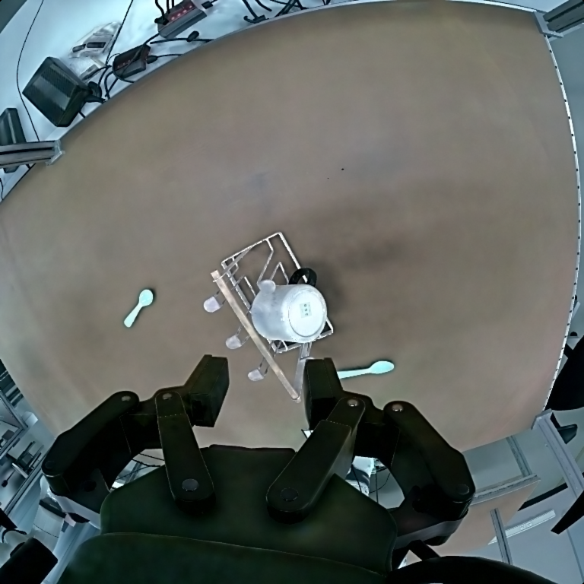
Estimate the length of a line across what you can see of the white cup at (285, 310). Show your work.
Actual span ≈ 11.9 cm
Endpoints: (252, 321), (323, 299)
Span in the image = √((323 − 252)² + (321 − 299)²) = 74 px
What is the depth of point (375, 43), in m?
0.346
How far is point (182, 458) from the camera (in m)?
0.069
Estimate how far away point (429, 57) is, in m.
0.339
